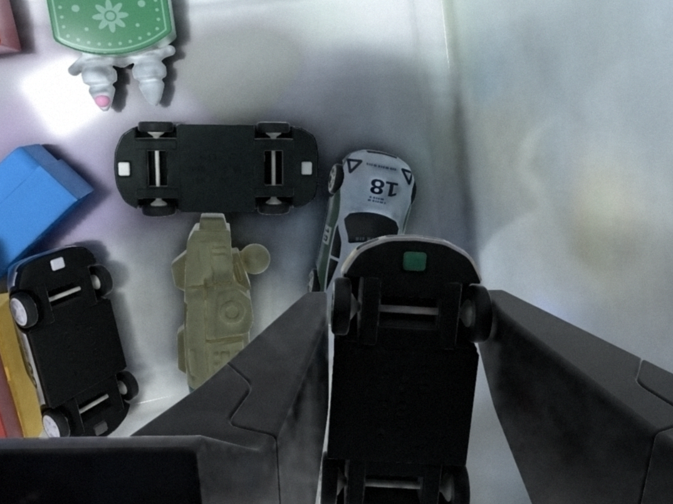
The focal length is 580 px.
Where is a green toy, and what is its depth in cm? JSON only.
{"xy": [121, 31], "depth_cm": 16.1}
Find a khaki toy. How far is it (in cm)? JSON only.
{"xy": [207, 315], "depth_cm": 17.7}
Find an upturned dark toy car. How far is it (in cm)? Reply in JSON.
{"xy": [403, 382], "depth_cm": 10.4}
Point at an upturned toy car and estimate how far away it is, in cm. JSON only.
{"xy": [54, 352], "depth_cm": 16.6}
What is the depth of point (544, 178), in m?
0.158
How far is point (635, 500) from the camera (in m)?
0.062
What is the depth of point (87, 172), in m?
0.182
